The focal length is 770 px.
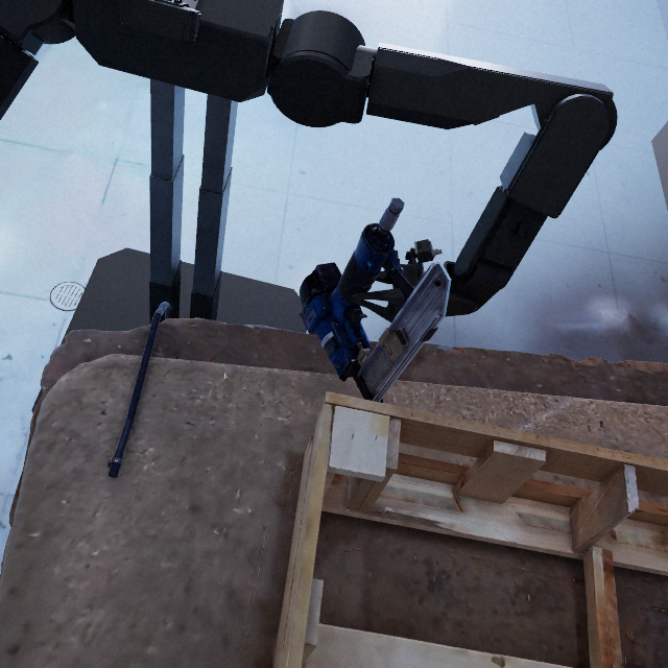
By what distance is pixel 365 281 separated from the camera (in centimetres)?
118.4

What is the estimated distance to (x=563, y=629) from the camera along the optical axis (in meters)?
1.21

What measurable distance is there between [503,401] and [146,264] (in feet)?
3.79

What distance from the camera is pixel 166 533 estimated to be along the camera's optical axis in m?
1.17

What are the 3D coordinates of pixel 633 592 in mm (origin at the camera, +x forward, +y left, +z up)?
(1263, -488, -422)

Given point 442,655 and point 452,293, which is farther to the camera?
point 452,293

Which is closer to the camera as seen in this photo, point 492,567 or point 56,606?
point 56,606

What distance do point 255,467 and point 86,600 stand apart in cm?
31.9

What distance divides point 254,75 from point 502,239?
427 mm

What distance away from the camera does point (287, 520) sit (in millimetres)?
1218

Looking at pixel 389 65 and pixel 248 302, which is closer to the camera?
pixel 389 65

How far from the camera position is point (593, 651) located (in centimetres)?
113.3

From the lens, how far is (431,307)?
3.480 feet

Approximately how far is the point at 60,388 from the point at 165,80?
524 mm

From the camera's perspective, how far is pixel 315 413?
1.33m

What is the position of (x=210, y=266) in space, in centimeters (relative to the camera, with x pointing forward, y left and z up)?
(162.5, 26.0, 14.2)

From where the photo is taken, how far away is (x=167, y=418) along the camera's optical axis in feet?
4.18
